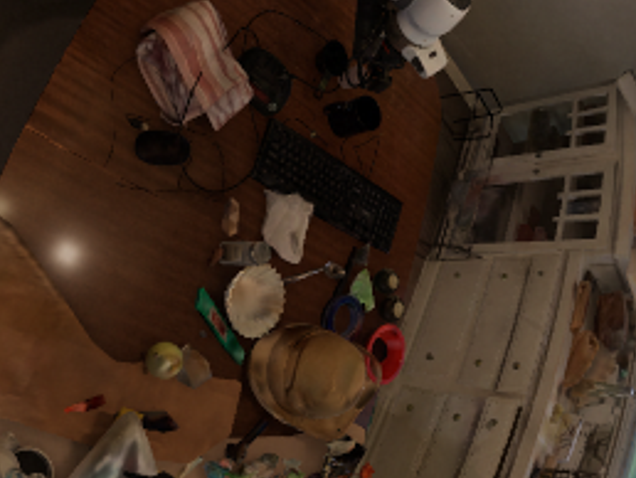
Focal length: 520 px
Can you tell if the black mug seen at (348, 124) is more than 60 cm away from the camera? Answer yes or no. Yes
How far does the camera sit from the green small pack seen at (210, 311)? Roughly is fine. About 95 cm
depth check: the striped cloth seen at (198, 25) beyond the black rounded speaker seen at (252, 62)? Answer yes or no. No
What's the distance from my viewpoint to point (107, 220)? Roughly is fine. About 83 cm
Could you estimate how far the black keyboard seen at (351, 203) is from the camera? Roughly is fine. About 120 cm
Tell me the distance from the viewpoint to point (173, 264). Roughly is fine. About 91 cm
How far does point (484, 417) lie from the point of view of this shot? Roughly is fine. About 199 cm
